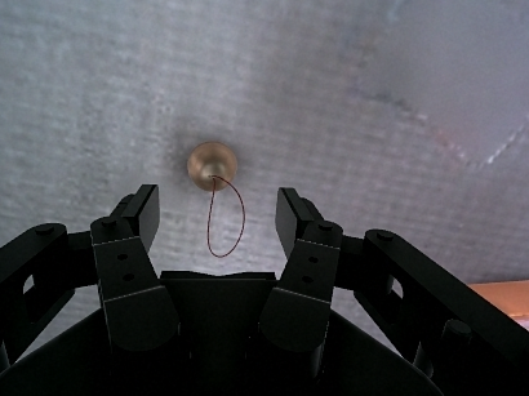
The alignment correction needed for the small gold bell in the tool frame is 0.1 centimeters to the left and 0.5 centimeters up.
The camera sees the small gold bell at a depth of 18.4 centimeters.
